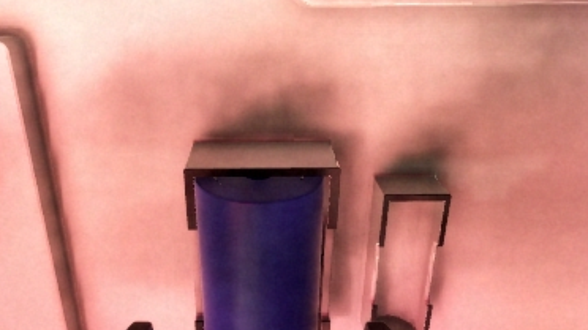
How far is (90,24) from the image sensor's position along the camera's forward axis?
0.387 ft

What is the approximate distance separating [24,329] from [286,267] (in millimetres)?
95

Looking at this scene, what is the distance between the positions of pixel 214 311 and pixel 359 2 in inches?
3.35

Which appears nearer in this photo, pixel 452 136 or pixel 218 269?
pixel 218 269

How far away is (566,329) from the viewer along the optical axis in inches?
6.69

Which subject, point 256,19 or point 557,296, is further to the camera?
point 557,296

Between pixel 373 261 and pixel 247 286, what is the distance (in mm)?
45

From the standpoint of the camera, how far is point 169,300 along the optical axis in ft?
0.506

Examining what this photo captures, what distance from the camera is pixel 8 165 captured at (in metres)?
0.123

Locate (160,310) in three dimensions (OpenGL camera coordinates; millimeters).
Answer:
(-45, -49, -155)

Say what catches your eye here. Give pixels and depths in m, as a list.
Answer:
- large blue cylinder [253, 255]: 0.110 m

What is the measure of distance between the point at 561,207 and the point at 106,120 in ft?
0.453

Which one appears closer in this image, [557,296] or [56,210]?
[56,210]

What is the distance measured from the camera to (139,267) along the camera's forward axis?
0.486 feet

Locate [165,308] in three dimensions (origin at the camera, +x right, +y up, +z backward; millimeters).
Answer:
(-44, -49, -155)

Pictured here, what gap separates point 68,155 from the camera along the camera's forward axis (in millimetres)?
132

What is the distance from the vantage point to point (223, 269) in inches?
4.49

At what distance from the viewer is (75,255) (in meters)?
0.145
